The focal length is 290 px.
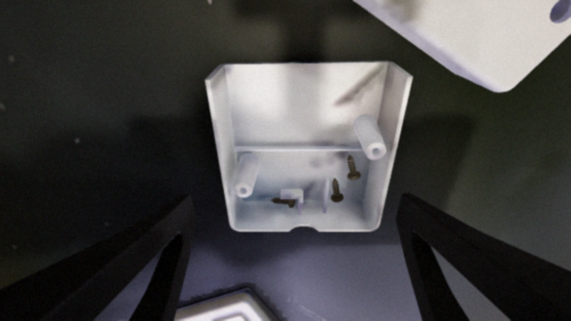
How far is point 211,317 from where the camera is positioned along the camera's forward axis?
0.531 feet

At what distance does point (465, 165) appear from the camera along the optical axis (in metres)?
0.120

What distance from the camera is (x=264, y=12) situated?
0.297ft

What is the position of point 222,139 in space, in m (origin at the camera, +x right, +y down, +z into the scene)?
(-0.021, -0.007, 0.098)

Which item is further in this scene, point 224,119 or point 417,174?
point 417,174

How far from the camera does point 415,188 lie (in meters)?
0.127

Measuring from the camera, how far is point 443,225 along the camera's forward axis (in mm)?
81

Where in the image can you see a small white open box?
(310, 125)

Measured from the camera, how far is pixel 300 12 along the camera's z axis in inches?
3.55

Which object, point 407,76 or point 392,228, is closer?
point 407,76

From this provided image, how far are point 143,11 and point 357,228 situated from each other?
10.7 centimetres

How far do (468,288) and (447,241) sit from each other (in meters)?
0.116

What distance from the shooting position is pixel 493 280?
6.3cm

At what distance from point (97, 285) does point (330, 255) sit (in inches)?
4.47

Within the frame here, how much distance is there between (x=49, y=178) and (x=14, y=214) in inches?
1.37

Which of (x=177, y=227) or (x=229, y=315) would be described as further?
(x=229, y=315)

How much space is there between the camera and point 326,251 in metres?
0.151

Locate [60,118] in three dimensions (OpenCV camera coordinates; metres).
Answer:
(-0.086, -0.016, 0.112)
